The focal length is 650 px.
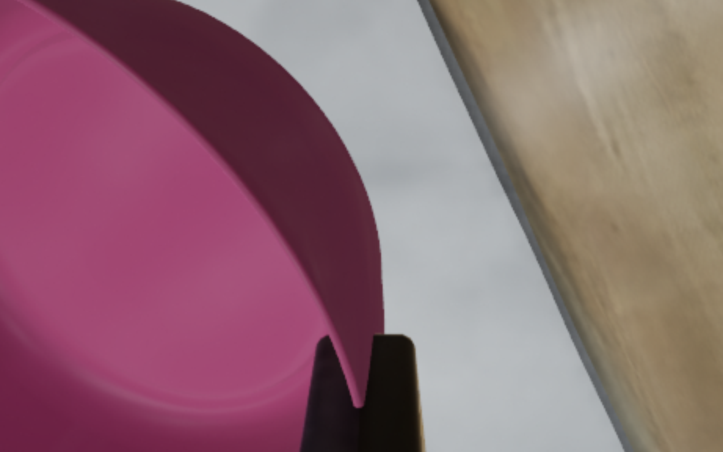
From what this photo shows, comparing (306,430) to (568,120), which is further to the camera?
(568,120)

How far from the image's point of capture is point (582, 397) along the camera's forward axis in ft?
0.628

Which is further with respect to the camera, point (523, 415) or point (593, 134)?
point (523, 415)

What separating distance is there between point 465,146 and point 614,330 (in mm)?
78

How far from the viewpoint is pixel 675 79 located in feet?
0.508

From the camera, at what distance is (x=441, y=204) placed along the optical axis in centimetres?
17.2

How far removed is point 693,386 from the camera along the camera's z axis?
19.4cm

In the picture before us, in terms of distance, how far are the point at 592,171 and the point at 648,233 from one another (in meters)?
0.024

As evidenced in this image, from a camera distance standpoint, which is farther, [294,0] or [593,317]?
[593,317]

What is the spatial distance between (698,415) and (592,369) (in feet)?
0.118

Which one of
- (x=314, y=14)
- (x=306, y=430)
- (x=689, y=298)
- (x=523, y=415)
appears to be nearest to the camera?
(x=306, y=430)

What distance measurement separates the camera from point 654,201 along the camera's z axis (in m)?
0.170

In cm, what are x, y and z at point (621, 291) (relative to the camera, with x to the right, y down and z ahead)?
(7.6, 1.9, 18.5)

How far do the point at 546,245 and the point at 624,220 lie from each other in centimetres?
2.3

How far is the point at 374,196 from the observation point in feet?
0.588

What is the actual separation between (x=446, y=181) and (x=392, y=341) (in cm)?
9.2

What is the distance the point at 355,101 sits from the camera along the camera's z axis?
0.166 meters

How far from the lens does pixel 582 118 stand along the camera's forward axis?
0.165 m

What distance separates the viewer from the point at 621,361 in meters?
0.197

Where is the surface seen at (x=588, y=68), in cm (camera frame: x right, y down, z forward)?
(5.7, -4.0, 15.9)

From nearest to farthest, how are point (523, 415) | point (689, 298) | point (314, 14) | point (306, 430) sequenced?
point (306, 430) < point (314, 14) < point (689, 298) < point (523, 415)

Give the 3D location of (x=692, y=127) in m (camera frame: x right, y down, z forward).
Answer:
(0.083, -0.025, 0.159)

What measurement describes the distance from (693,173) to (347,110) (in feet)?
0.300
